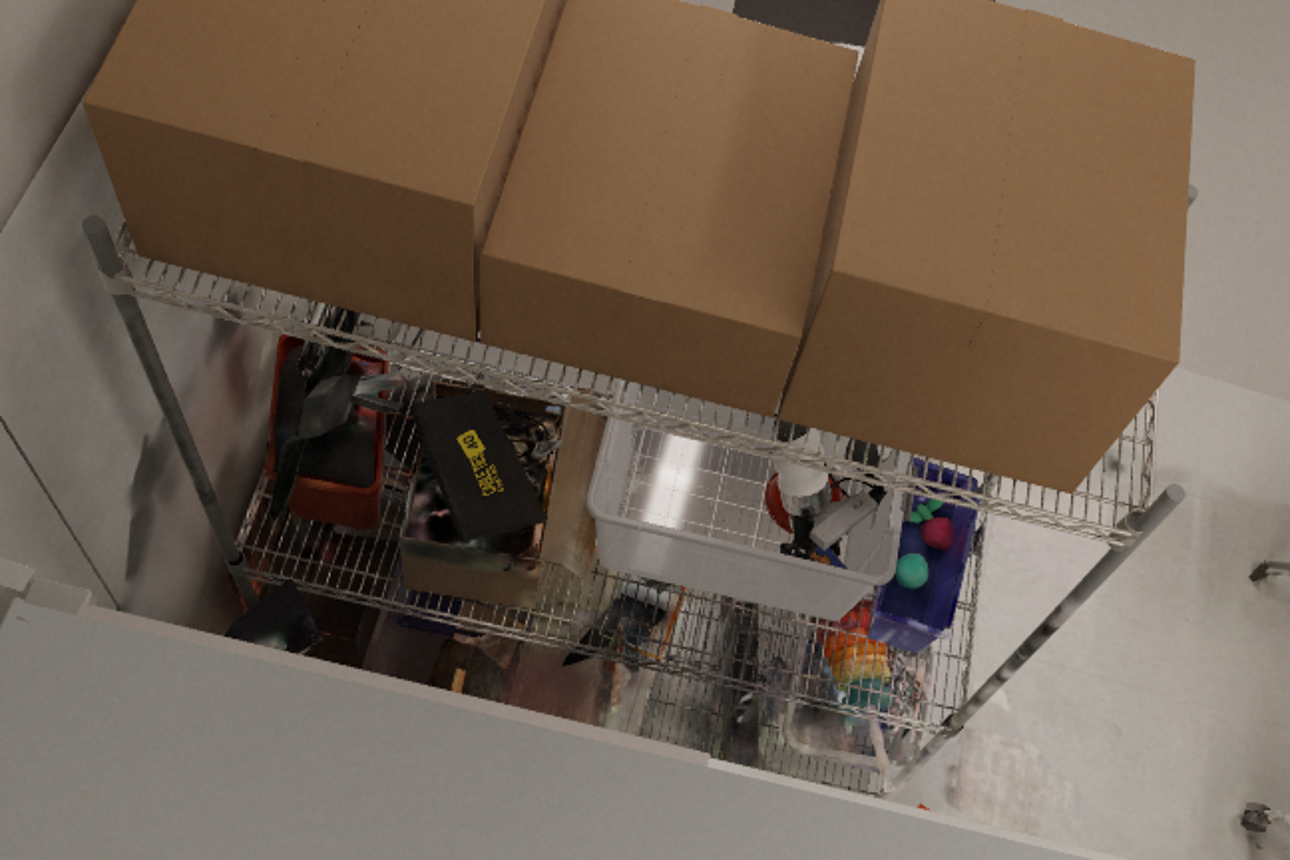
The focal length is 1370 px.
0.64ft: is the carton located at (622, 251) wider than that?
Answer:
Yes
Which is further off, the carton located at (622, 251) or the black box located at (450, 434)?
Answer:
The black box
